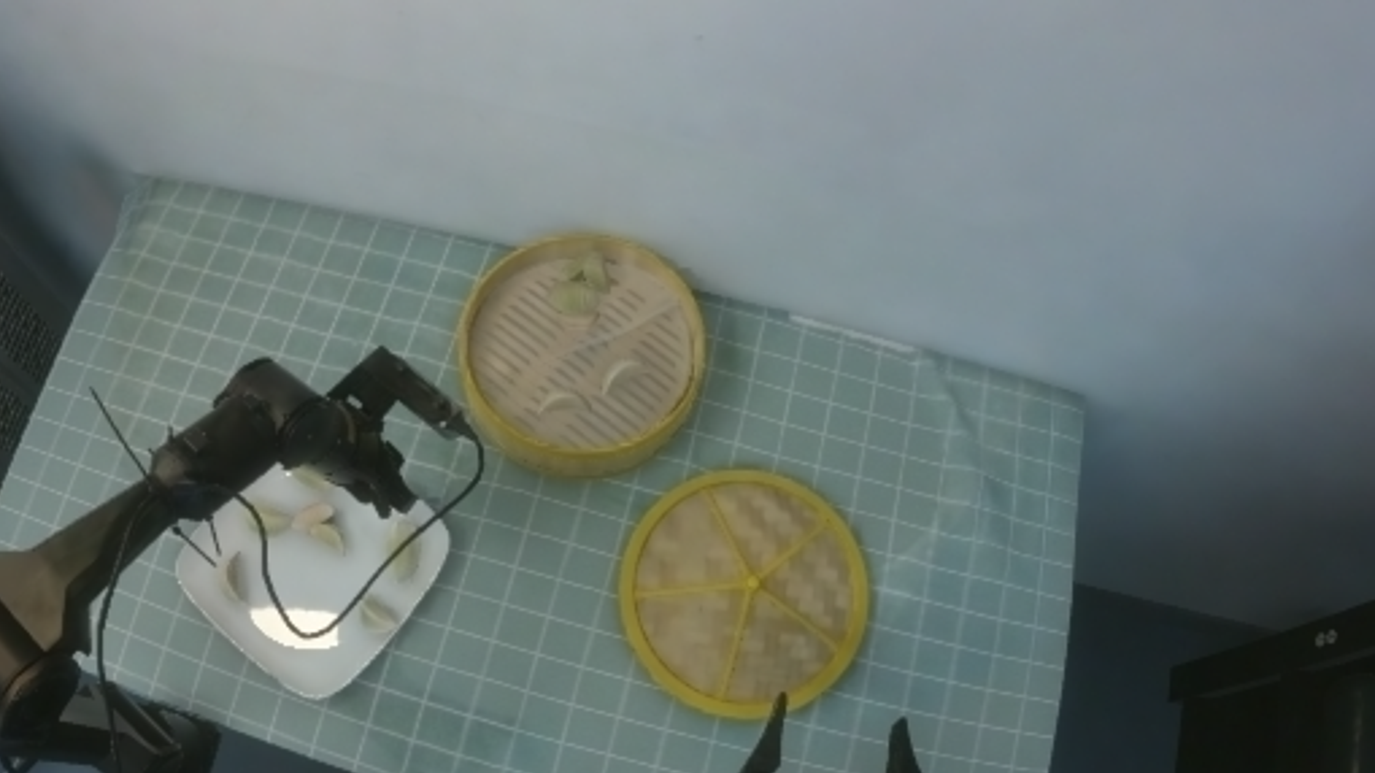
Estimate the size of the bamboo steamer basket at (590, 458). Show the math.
True size ≈ 27.0 cm
Opposite edges: (582, 235), (582, 480)
Size in the image = 480 - 235 = 245 px
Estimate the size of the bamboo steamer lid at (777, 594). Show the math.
True size ≈ 25.9 cm
Opposite edges: (618, 594), (869, 594)
Size in the image = 869 - 618 = 251 px
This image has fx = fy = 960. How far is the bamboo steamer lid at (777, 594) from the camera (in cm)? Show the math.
Distance from the camera = focal length × true size / size in the image = 960 × 25.9 / 251 = 99.1 cm
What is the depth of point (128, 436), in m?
1.00
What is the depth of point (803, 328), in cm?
107.9
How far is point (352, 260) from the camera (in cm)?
109.6
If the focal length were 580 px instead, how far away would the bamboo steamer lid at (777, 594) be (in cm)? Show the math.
Distance from the camera = focal length × true size / size in the image = 580 × 25.9 / 251 = 59.8 cm
